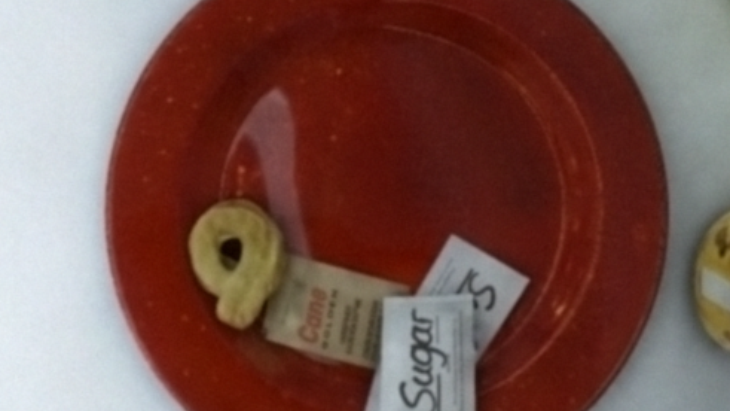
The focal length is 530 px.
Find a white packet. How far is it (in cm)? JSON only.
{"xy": [421, 352], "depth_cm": 22.0}
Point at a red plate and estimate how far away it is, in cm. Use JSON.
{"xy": [479, 84], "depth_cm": 25.2}
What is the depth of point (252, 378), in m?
0.215
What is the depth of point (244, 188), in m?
0.240
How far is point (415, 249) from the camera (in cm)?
23.8
